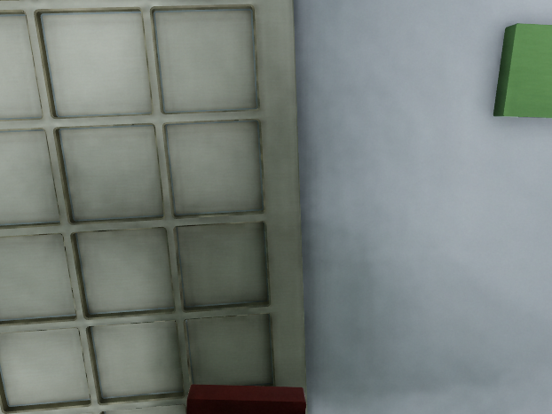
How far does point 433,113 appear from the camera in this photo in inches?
5.13

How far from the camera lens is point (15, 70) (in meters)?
0.11

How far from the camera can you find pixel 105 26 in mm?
114

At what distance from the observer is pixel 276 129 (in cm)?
12.0

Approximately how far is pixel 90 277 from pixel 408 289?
0.325 ft

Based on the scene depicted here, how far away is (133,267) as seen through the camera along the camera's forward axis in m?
0.13

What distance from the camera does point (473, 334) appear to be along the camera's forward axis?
0.15 meters

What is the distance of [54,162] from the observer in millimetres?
116

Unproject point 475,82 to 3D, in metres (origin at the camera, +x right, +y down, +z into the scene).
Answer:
(0.059, -0.037, 0.130)

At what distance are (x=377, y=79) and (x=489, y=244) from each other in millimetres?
64

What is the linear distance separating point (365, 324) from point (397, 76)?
78mm

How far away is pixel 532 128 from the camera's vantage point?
13.4 centimetres

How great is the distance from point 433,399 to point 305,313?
57mm

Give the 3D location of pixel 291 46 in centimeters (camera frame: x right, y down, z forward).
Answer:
(0.4, -4.3, 11.6)

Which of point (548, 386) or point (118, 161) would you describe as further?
point (548, 386)

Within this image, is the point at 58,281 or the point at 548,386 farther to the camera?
the point at 548,386
